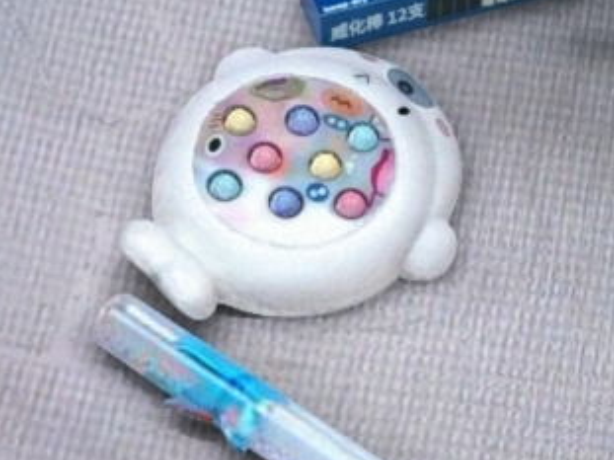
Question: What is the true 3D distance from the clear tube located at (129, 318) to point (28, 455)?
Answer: 11 cm

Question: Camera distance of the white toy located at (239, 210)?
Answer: 200 cm

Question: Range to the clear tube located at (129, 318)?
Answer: 196 cm

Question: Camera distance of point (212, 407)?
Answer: 193 cm

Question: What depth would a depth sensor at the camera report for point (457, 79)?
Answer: 211 cm

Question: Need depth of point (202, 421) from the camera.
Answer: 197 cm

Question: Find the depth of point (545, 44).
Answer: 212 cm

